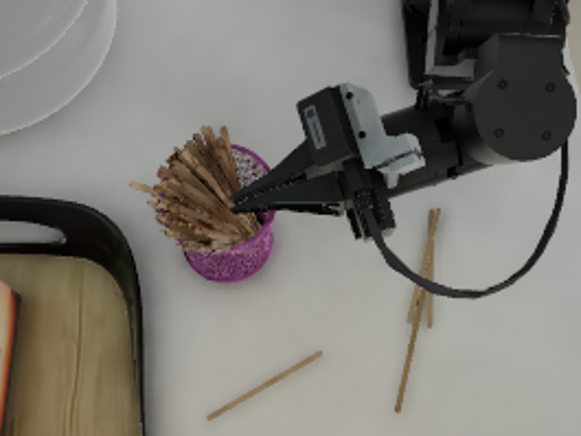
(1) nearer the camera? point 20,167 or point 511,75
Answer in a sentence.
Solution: In the comparison between point 20,167 and point 511,75, the closer to the camera is point 511,75.
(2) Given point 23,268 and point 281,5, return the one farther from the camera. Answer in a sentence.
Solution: Of point 23,268 and point 281,5, the more distant from the viewpoint is point 281,5.
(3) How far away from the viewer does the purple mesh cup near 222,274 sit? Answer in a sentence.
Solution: The purple mesh cup near 222,274 has a depth from the camera of 23.9 in.
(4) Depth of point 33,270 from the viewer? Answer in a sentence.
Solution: From the viewpoint of this photo, point 33,270 is 24.5 in away.
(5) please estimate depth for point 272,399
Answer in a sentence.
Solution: From where the picture was taken, point 272,399 is about 23.3 in away.
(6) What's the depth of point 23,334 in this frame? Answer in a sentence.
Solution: Point 23,334 sits 23.8 in from the camera.
